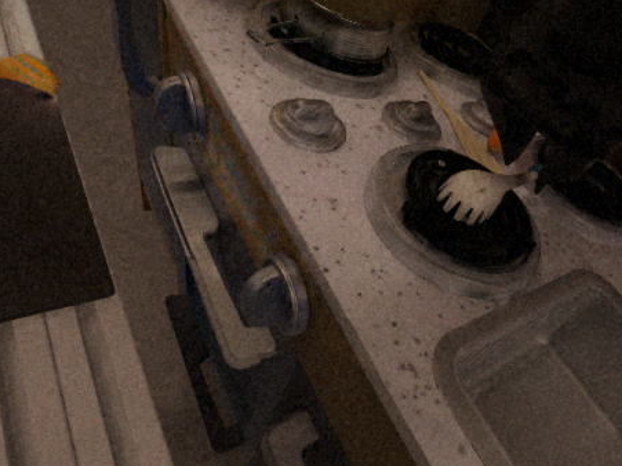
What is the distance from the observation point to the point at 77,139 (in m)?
1.080

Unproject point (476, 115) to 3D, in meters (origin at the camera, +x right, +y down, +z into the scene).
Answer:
(0.158, -0.111, 0.358)

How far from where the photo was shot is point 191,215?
38.8 centimetres

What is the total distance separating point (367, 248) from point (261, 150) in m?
0.093

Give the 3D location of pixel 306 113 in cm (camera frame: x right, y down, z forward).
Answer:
(0.1, -7.8, 27.7)

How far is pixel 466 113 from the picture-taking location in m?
0.362

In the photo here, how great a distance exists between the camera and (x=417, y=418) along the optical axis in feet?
0.552

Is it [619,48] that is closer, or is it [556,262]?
[619,48]

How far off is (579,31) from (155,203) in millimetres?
757

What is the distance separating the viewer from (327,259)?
0.715ft

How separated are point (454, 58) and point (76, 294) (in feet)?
1.301

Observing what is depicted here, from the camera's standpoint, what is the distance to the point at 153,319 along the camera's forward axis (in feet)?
2.691

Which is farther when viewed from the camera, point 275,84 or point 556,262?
point 275,84

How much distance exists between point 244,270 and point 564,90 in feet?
0.879

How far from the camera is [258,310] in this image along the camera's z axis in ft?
0.853

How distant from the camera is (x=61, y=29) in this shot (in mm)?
1345

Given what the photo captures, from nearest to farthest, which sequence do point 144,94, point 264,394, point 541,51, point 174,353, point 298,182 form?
point 541,51, point 298,182, point 264,394, point 144,94, point 174,353
